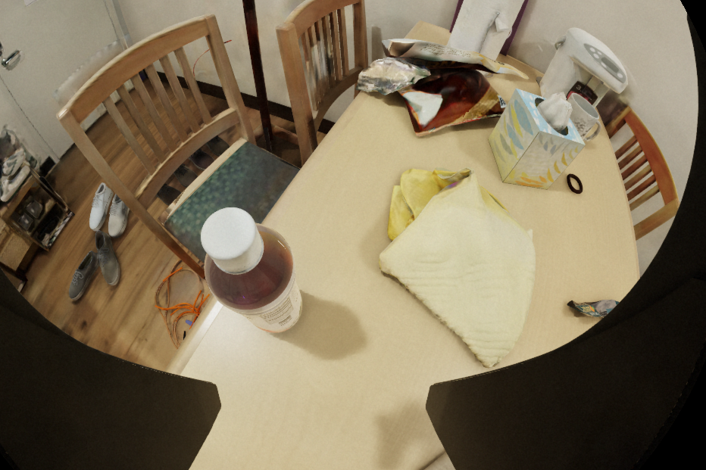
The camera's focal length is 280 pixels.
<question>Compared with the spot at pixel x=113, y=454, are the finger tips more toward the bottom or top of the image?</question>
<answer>Top.</answer>
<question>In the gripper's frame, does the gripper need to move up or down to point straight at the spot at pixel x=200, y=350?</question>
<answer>Down.</answer>
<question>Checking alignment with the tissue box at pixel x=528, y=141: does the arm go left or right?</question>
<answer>Right.</answer>
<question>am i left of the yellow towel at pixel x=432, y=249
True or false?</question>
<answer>True.</answer>
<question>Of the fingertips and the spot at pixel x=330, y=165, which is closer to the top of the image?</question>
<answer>The spot at pixel x=330, y=165.</answer>
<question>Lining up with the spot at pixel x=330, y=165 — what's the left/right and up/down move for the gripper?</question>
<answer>Right by 8 mm, up by 105 mm.</answer>
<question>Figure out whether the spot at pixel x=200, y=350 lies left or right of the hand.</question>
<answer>Left.</answer>
